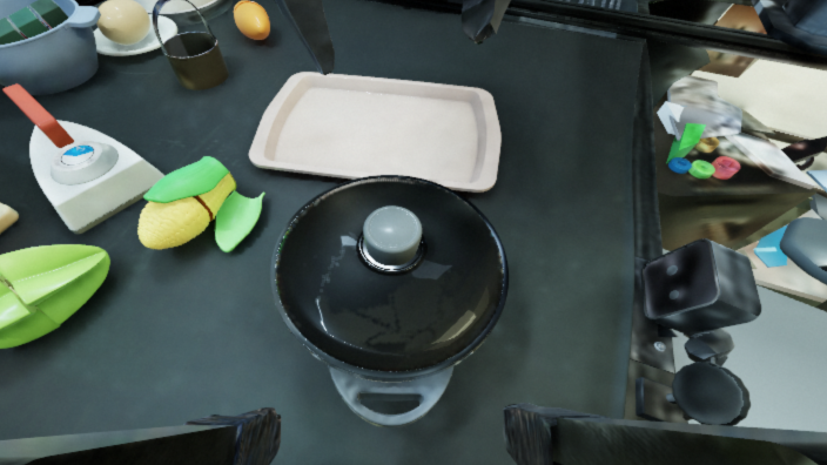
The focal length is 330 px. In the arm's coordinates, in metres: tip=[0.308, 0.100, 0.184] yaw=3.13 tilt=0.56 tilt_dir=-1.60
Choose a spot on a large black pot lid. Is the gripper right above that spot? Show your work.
Large black pot lid: pixel (436, 256)
Going straight down, the gripper lands at: (386, 443)
Gap right in the picture: about 0.024 m
Gap up in the picture: about 0.075 m
Picture right, in the arm's axes = (cos(yaw), sin(yaw)) = (cos(3.13), sin(3.13)) = (-1.000, 0.012)
Picture up, in the arm's axes = (-sin(yaw), cos(yaw)) = (-0.012, -1.000)
Move = gap right * picture right + gap up * picture up = 0.024 * (-1.000, 0.012) + 0.075 * (-0.012, -1.000) = (-0.025, -0.075) m
Target = tip + move = (0.308, 0.100) + (-0.025, -0.075) = (0.283, 0.025) m
Length of the move = sqrt((-0.025)^2 + (-0.075)^2) = 0.079 m
Lined up (within 0.02 m)? 0.079 >= 0.02, so no
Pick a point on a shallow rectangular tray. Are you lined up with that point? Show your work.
Shallow rectangular tray: pixel (316, 126)
Going straight down, the gripper lands at: (386, 443)
Gap right in the picture: about -0.068 m
Gap up in the picture: about 0.277 m
Picture right, in the arm's axes = (cos(yaw), sin(yaw)) = (cos(3.13), sin(3.13)) = (-1.000, 0.012)
Picture up, in the arm's axes = (-sin(yaw), cos(yaw)) = (-0.012, -1.000)
Move = gap right * picture right + gap up * picture up = -0.068 * (-1.000, 0.012) + 0.277 * (-0.012, -1.000) = (0.065, -0.278) m
Target = tip + move = (0.308, 0.100) + (0.065, -0.278) = (0.373, -0.178) m
Length of the move = sqrt(0.065^2 + (-0.278)^2) = 0.285 m
Lined up (within 0.02 m)? 0.285 >= 0.02, so no
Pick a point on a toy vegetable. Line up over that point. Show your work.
Toy vegetable: pixel (228, 235)
Going straight down, the gripper lands at: (386, 443)
Gap right in the picture: about -0.120 m
Gap up in the picture: about 0.141 m
Picture right, in the arm's axes = (cos(yaw), sin(yaw)) = (cos(3.13), sin(3.13)) = (-1.000, 0.012)
Picture up, in the arm's axes = (-sin(yaw), cos(yaw)) = (-0.012, -1.000)
Move = gap right * picture right + gap up * picture up = -0.120 * (-1.000, 0.012) + 0.141 * (-0.012, -1.000) = (0.118, -0.142) m
Target = tip + move = (0.308, 0.100) + (0.118, -0.142) = (0.426, -0.042) m
Length of the move = sqrt(0.118^2 + (-0.142)^2) = 0.185 m
Lined up already (within 0.02 m)? 0.185 >= 0.02, so no
